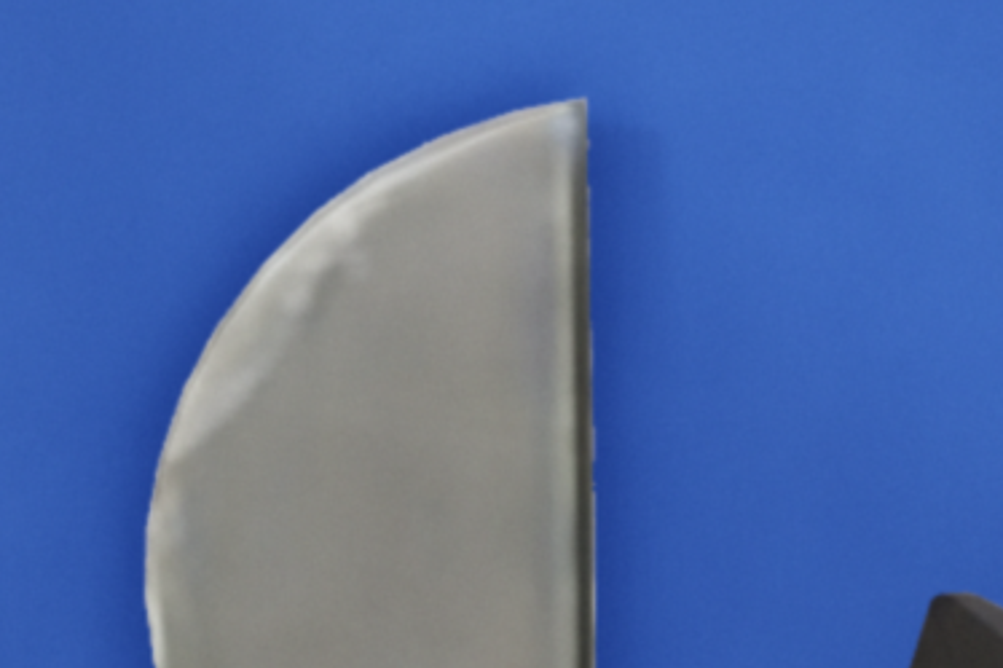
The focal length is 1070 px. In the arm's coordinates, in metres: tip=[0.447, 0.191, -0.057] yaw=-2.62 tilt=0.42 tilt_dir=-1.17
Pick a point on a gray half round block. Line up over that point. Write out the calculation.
Gray half round block: at (352, 374)
Where the gripper would land: (383, 555)
Gap right in the image ≈ -0.003 m
Gap up in the image ≈ 0.019 m
Image right, in the arm's axes = (cos(yaw), sin(yaw)) = (cos(-2.62), sin(-2.62)) = (-0.867, -0.498)
Image up, in the arm's axes = (-sin(yaw), cos(yaw)) = (0.498, -0.867)
Move = gap right × image right + gap up × image up = -0.003 × (-0.867, -0.498) + 0.019 × (0.498, -0.867) = (0.012, -0.015) m
Target = tip + move = (0.447, 0.191) + (0.012, -0.015) = (0.459, 0.176) m
Distance to move = √(0.012² + (-0.015)²) = 0.019 m
Already lined up (within 0.02 m)? 0.019 < 0.02, so yes
